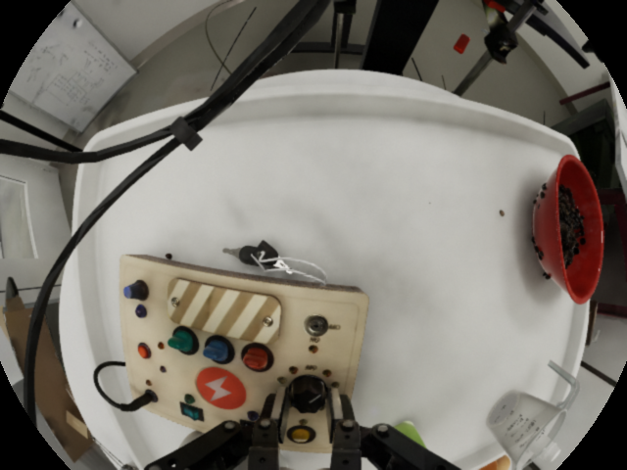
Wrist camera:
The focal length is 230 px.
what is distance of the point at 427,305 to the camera 17.4 centimeters
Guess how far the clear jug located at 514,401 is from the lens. 14.4 centimeters
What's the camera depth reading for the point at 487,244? 17.8 centimeters
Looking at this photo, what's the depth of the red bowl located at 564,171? 15.1 centimeters
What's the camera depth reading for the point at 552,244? 13.5 centimeters
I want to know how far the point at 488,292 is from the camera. 17.5 centimeters
